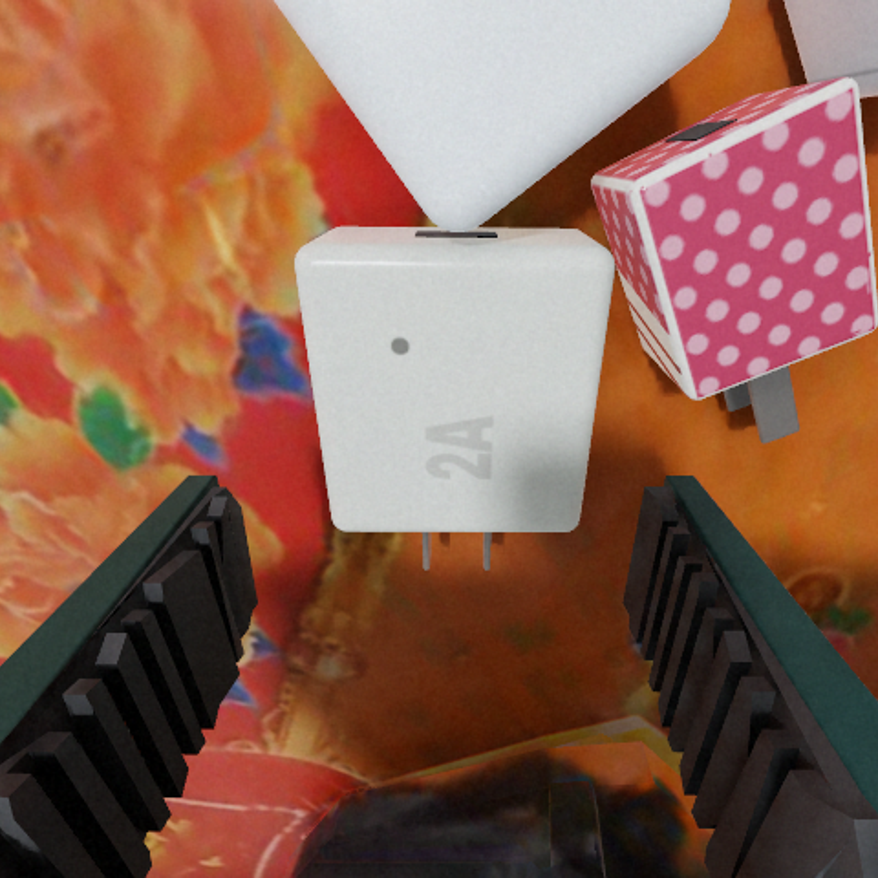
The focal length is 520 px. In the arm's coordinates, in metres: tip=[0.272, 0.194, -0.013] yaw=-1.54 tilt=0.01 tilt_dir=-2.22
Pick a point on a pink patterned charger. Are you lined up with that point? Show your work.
Pink patterned charger: at (772, 192)
Spot straight below the gripper: (444, 504)
Error right in the image ≈ 0.041 m
Error up in the image ≈ 0.048 m
Image right, in the arm's axes = (cos(yaw), sin(yaw)) = (cos(-1.54), sin(-1.54)) = (0.031, -1.000)
Image up, in the arm's axes = (-sin(yaw), cos(yaw)) = (1.000, 0.031)
Move = error right · image right + error up · image up = 0.041 · (0.031, -1.000) + 0.048 · (1.000, 0.031) = (0.049, -0.040) m
New position = tip + move = (0.272, 0.194) + (0.049, -0.040) = (0.321, 0.154) m
Length of the move = √(0.049² + (-0.040)²) = 0.063 m
Lined up (within 0.02 m)? 0.063 ≥ 0.02, so no
